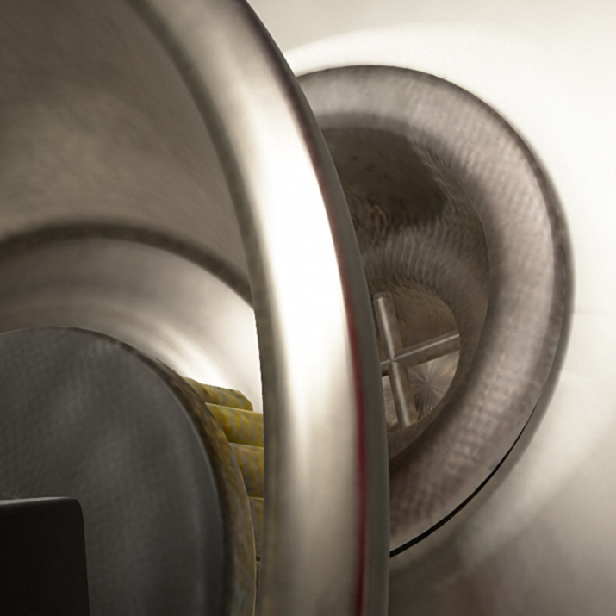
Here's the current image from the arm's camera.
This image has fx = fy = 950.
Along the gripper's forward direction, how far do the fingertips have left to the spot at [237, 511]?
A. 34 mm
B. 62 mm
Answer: B.
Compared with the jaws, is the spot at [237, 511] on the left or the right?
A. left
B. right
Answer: A.
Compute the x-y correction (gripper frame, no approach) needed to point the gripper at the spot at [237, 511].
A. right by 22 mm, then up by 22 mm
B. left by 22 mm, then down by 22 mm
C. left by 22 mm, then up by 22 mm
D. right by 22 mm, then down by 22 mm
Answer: B.
